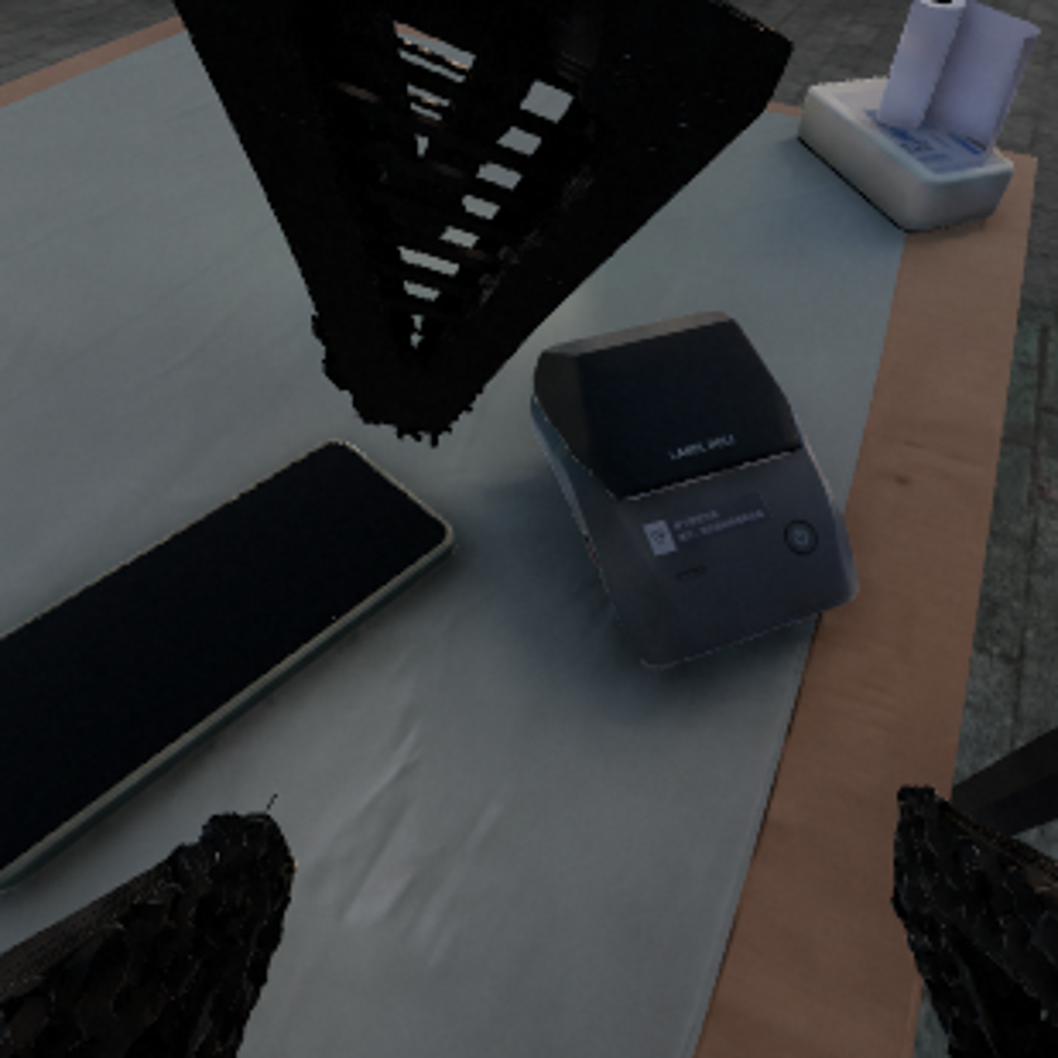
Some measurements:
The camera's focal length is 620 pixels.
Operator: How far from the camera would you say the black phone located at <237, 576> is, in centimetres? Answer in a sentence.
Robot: The depth of the black phone located at <237, 576> is 22.0 centimetres.
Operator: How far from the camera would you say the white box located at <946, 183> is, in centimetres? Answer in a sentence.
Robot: The depth of the white box located at <946, 183> is 35.4 centimetres.
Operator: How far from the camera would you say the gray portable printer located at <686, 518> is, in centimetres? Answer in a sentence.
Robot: The depth of the gray portable printer located at <686, 518> is 19.8 centimetres.
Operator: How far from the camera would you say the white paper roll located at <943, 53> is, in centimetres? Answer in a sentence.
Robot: The depth of the white paper roll located at <943, 53> is 35.8 centimetres.
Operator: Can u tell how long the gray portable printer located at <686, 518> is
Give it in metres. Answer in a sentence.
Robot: From one end to the other, the gray portable printer located at <686, 518> is roughly 0.117 metres.
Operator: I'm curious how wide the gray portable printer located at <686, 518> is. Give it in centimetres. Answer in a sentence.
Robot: The gray portable printer located at <686, 518> is approximately 8.3 centimetres in width.
